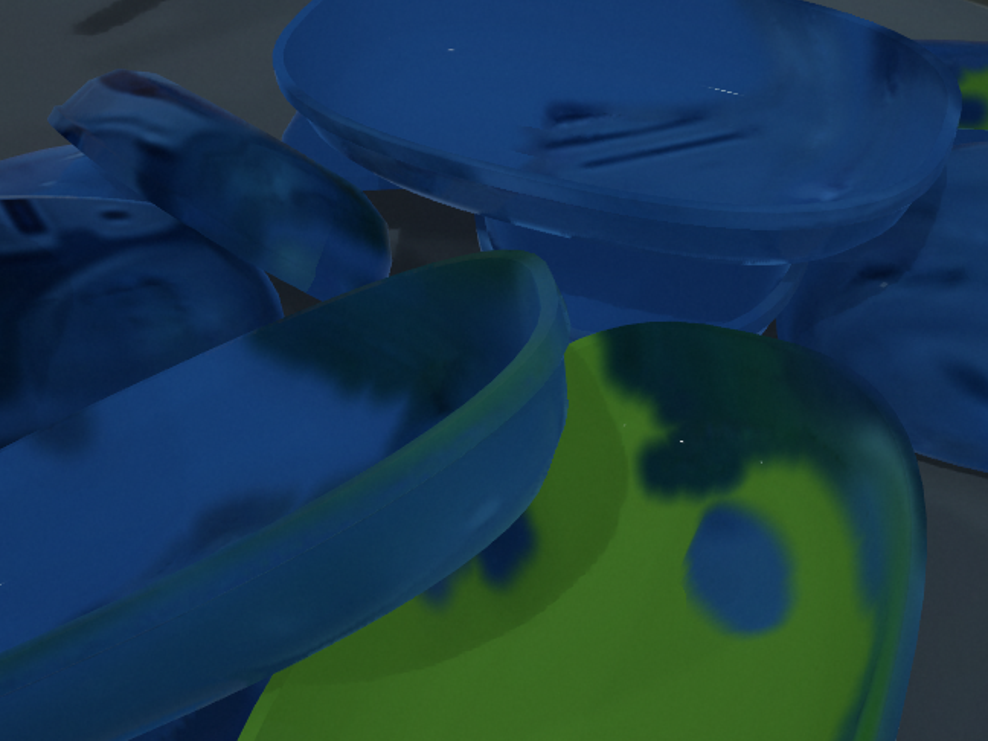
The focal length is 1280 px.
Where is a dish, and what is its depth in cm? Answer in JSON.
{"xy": [519, 133], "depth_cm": 22.8}
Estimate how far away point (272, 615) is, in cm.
11.8
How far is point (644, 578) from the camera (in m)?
0.165
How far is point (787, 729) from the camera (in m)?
0.143
